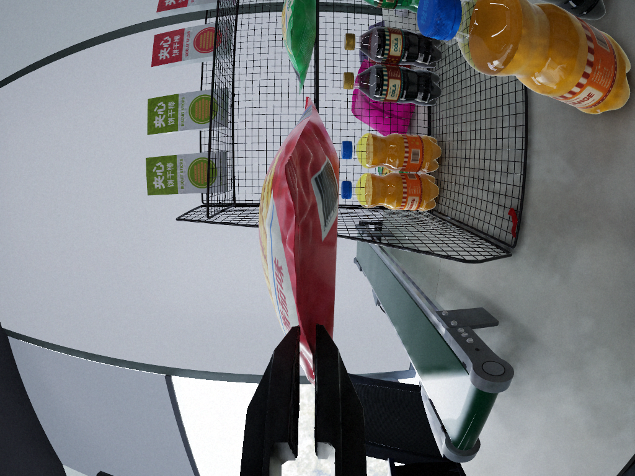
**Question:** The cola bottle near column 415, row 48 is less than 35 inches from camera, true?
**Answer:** yes

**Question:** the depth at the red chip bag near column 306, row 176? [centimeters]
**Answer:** about 10.0 centimeters

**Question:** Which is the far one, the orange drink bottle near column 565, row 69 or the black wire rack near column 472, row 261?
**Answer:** the black wire rack

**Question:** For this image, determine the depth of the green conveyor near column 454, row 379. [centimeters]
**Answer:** about 25.3 centimeters

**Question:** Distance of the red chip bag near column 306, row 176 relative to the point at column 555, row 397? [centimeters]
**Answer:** about 28.1 centimeters

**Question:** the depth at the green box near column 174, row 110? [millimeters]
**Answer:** about 413 millimeters

